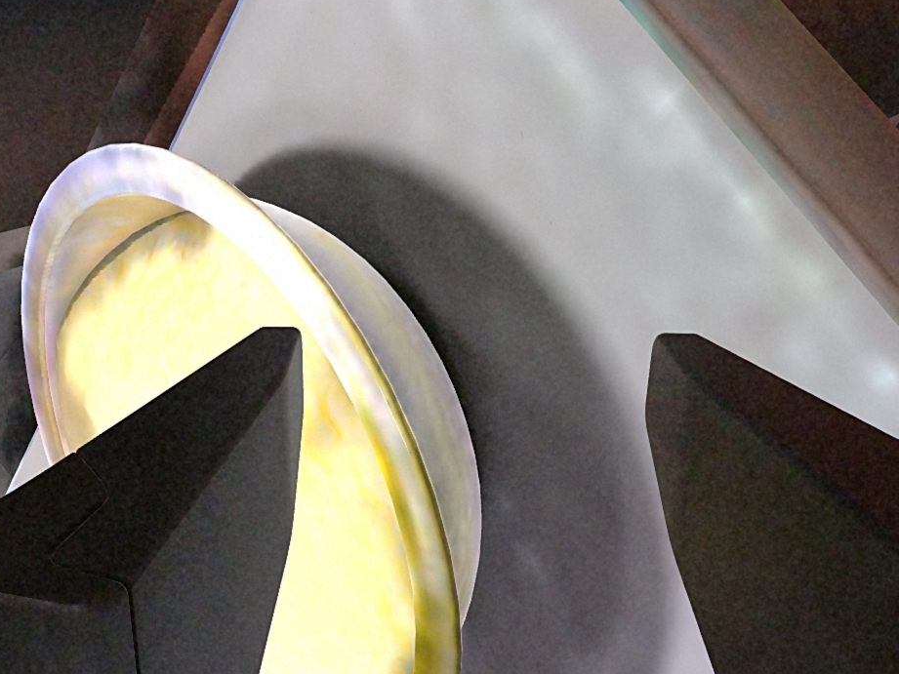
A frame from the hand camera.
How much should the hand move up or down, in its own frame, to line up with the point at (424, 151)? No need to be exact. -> Down by 2 centimeters
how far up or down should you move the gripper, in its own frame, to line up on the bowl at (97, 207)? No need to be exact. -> Down by 4 centimeters
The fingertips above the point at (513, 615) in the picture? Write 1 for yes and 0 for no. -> 1
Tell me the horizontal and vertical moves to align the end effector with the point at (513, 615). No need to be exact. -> Right by 2 centimeters and down by 14 centimeters
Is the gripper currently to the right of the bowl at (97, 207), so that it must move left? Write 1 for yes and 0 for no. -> 1
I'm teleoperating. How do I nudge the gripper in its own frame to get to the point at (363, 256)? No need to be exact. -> Left by 2 centimeters, down by 5 centimeters and forward by 15 centimeters
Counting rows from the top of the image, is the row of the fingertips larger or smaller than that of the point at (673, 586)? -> Smaller
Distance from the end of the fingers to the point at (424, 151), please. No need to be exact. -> 14 centimeters
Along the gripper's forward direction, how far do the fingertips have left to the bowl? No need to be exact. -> 16 centimeters
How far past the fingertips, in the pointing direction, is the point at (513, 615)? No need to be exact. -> 12 centimeters
